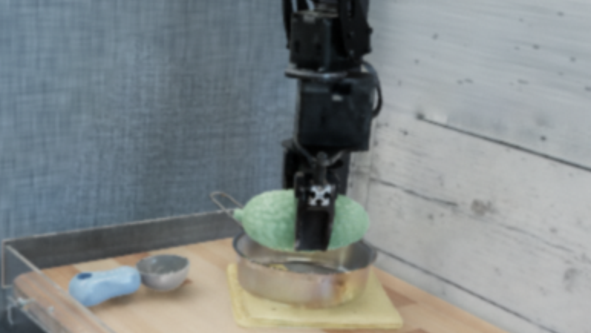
What distance is point (404,178) from the camera at? Round it.
Answer:
67 cm, roughly.
What's the depth to the yellow cloth seen at (360,318)? Round it.
Answer:
The camera is 60 cm from the yellow cloth seen at (360,318).
How far is it from point (388,125) over to the yellow cloth seen at (360,318)? Round it.
Answer:
About 15 cm apart.
Judging from the image, how far is point (568,11) from point (371,203)? Round it.
Answer:
Straight line: 21 cm.
Does the camera see point (568,11) at a greater distance than point (397,117)? (Y/N)
Answer:
N
Checking: how far is point (538,74) from my camera right now? Round it.
Answer:
58 cm or so.
